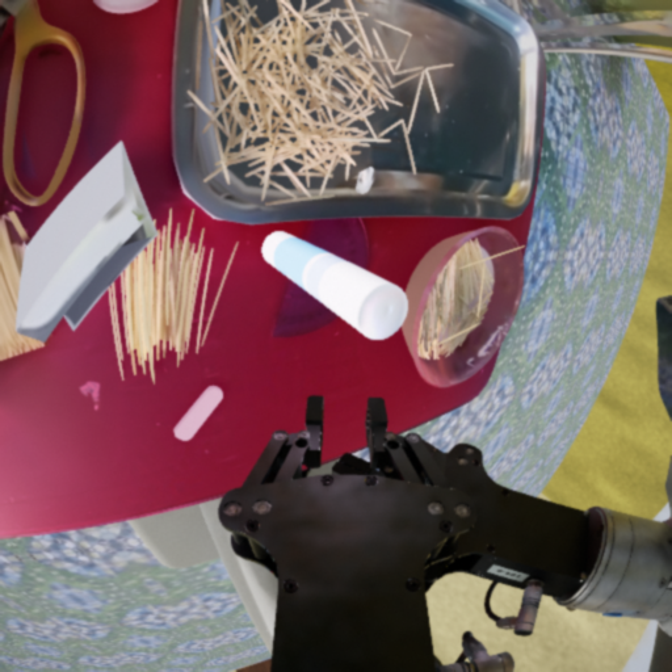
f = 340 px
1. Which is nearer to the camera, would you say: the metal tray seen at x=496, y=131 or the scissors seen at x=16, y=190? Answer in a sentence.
That would be the scissors.
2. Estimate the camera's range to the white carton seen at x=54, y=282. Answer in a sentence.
It's 0.051 meters away.
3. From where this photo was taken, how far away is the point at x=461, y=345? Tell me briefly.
0.325 meters, roughly.
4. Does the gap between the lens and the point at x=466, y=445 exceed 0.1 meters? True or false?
true
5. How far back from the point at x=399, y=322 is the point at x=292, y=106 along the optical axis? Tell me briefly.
Looks like 0.028 meters.
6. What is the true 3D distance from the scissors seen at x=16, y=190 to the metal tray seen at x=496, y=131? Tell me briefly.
Somewhere around 0.340 meters.
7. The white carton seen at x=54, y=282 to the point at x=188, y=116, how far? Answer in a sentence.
The distance is about 0.122 meters.
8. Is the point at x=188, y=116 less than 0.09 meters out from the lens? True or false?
false
